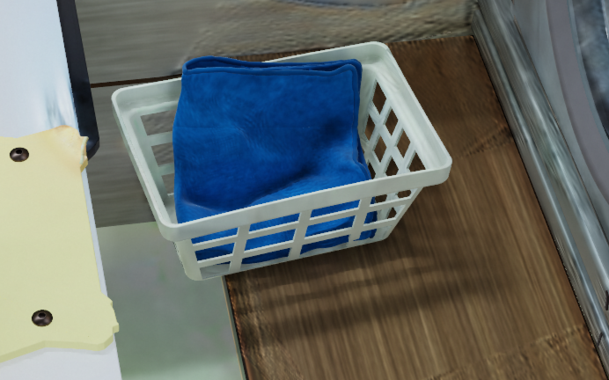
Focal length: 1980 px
> If I'm looking through this camera, how far away is the surface at column 433, row 137? In inches, please. Answer in JSON.
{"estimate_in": 38.6}
> If I'm looking through this camera, how far away is the white plastic basket located at column 431, row 154? In inches, please. Answer in JSON.
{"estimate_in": 38.7}
> If I'm looking through this camera, how far away is the surface at column 192, row 157? In inches, please. Answer in JSON.
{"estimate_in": 39.1}
> If I'm looking through this camera, how far away is the surface at column 460, row 58? In inches, please. Answer in JSON.
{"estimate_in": 44.0}
> If I'm looking through this camera, how far away is the surface at column 382, row 56? In inches, please. Answer in JSON.
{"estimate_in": 40.5}
